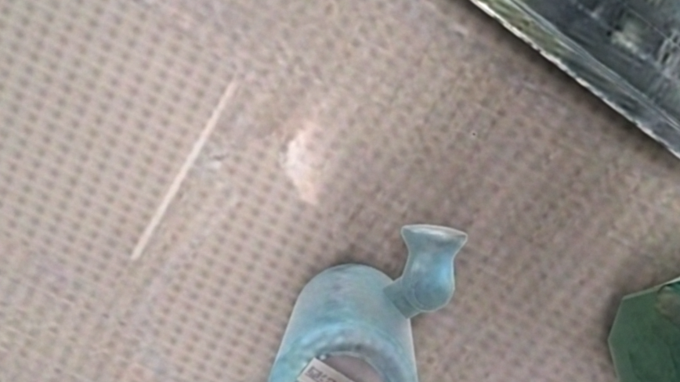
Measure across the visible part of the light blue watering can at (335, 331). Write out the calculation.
Actual span ≈ 6.2 cm
Endpoints: (290, 318), (414, 355)
Span in the image = sqrt((414 - 290)^2 + (355 - 318)^2) = 129 px
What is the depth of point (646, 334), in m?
0.238
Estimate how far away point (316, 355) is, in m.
0.188
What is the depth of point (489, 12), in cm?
24.2
